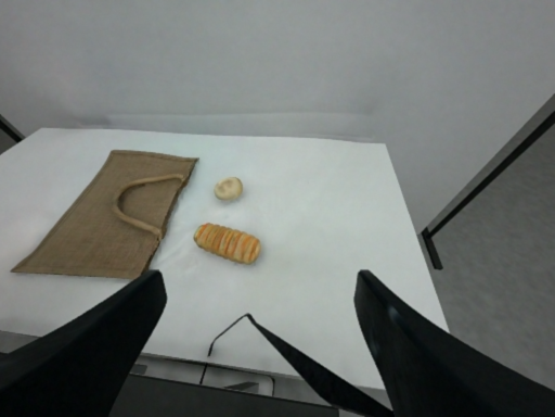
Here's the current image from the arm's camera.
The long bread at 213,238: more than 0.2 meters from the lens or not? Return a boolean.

true

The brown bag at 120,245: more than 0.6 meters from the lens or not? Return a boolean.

false

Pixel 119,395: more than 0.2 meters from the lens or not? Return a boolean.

true

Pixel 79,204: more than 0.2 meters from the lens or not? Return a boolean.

true

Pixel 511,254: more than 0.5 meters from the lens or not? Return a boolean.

true

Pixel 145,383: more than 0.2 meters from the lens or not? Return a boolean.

true

